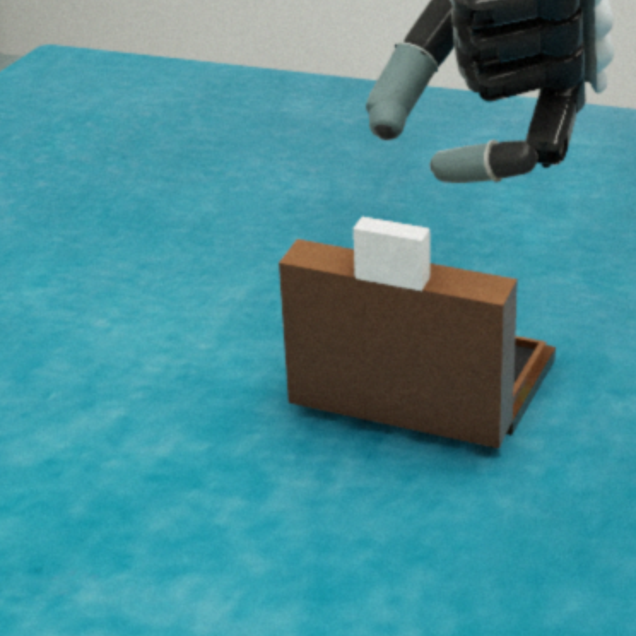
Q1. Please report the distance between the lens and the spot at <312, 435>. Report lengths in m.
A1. 0.694 m

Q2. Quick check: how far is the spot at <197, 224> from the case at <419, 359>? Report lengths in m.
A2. 0.270 m

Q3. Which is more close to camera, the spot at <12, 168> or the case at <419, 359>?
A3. the case at <419, 359>

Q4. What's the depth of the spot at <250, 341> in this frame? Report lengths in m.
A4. 0.773 m

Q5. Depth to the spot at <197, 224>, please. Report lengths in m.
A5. 0.899 m

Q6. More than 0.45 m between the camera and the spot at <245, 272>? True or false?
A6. true

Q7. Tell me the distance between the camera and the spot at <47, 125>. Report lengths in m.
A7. 1.041 m

